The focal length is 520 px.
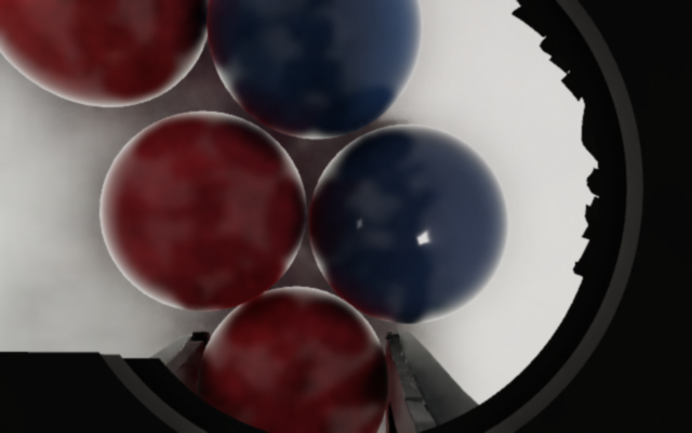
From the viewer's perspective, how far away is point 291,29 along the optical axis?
0.236ft

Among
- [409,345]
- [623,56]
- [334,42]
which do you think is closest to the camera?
[623,56]

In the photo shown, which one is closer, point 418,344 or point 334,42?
point 334,42

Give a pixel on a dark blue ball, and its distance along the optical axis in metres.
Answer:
[413,253], 0.078 metres

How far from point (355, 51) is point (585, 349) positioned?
6.4 cm

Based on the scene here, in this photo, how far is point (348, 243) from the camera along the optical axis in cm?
8.2

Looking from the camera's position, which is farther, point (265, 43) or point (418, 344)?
point (418, 344)

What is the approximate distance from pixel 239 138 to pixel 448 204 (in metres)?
0.035

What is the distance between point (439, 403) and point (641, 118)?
2.42 inches

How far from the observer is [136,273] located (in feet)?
0.272

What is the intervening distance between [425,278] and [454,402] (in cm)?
1.8

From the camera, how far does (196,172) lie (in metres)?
0.079

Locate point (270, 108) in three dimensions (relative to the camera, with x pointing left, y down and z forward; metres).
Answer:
(0.012, -0.017, 0.081)

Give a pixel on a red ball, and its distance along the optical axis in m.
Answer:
[227, 214], 0.079 m

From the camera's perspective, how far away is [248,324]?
90 mm

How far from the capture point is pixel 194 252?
0.079 meters

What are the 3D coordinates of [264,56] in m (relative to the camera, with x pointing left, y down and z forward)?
(0.012, -0.023, 0.075)

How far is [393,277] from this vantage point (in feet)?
0.263

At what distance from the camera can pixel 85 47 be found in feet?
0.247
